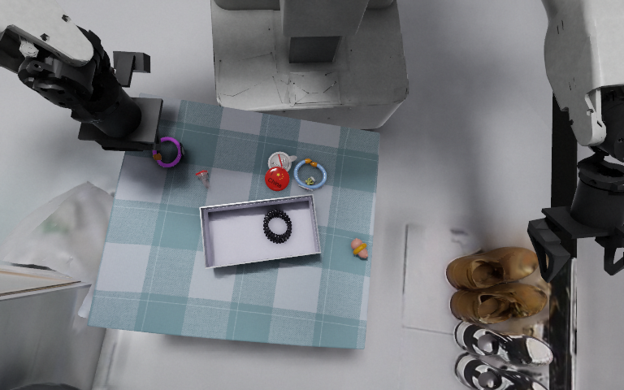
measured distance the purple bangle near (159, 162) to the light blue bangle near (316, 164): 0.279 m.
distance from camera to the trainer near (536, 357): 1.021 m.
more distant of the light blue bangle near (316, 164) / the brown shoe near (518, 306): The brown shoe.
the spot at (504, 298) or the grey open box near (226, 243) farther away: The spot at (504, 298).
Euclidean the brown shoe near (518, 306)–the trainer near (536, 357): 0.150 m.
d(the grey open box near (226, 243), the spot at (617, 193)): 0.559 m.
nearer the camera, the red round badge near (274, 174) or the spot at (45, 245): The red round badge near (274, 174).
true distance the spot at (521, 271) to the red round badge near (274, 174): 0.862 m.
